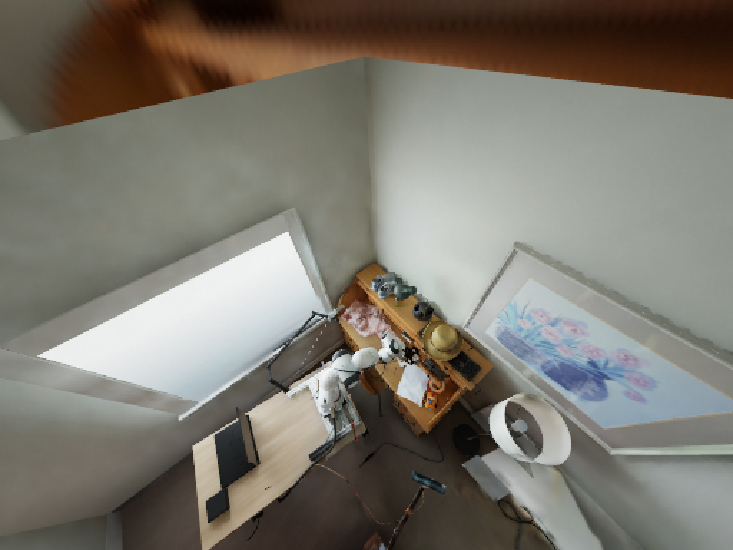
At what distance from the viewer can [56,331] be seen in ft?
3.184

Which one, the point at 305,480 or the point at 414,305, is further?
the point at 305,480

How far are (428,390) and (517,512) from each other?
1.277 metres

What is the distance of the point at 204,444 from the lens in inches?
67.05

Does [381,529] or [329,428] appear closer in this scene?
[329,428]

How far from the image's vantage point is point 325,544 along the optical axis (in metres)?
1.836

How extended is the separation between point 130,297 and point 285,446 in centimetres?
141.0

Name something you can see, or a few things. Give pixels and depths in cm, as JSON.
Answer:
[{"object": "straw hat", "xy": [450, 344], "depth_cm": 150.5}, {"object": "white floor lamp", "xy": [553, 434], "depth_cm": 129.8}, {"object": "laptop computer", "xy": [234, 463], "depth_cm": 160.1}]

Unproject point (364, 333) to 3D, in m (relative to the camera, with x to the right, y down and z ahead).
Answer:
(-0.021, 0.558, 2.162)

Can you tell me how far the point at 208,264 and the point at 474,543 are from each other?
2838mm

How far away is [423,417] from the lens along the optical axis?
172.4 cm

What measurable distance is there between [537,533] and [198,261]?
124.26 inches

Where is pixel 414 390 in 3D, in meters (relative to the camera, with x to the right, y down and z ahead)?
(0.393, 0.945, 1.842)

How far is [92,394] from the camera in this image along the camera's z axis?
4.044 feet

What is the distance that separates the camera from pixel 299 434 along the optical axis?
1.709m

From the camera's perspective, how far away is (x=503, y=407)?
1.306m

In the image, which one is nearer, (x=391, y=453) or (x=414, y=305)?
(x=414, y=305)

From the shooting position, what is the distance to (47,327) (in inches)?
37.16
